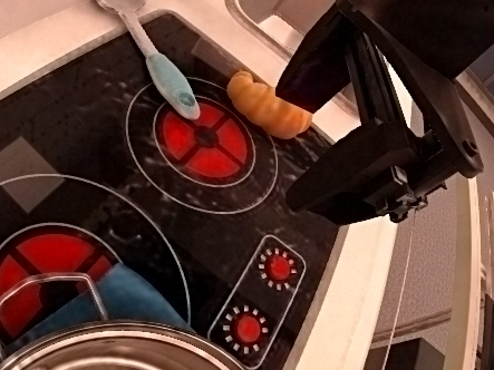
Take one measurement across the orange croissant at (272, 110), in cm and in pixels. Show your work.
Physical span ≈ 5.5 cm
Edges: (230, 81), (302, 132)
Span in pixels = √((302 - 230)² + (132 - 81)²) = 88 px
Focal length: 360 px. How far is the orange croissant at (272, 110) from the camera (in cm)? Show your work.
Depth = focal length · physical span / span in pixels = 360 · 5.5 / 88 = 22.5 cm
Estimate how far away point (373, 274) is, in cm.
20.4
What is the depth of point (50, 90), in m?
0.164
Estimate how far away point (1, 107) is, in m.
0.146
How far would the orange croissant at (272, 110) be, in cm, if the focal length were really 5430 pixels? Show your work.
Depth = focal length · physical span / span in pixels = 5430 · 5.5 / 88 = 339.4 cm
